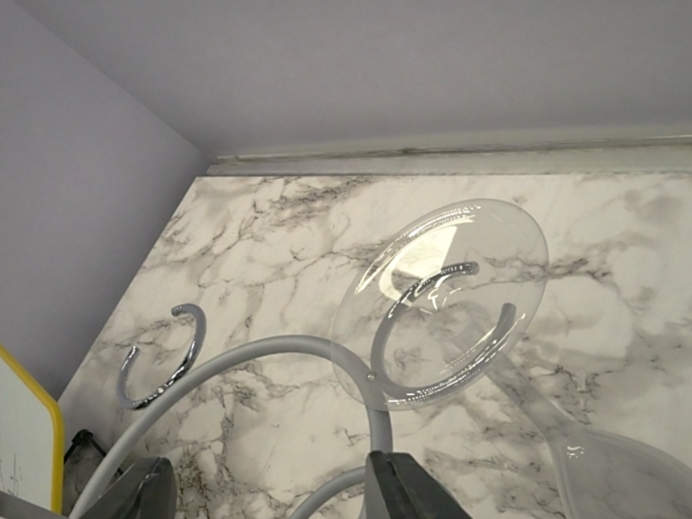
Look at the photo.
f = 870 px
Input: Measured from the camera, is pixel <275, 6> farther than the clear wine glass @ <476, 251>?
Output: Yes
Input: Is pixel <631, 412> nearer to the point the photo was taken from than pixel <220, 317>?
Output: Yes
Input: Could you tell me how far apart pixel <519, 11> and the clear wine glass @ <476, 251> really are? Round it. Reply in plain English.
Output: 34 cm
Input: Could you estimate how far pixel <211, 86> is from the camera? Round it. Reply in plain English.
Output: Roughly 86 cm from the viewpoint.
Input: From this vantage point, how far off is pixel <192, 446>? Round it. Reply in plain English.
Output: Close to 71 cm.
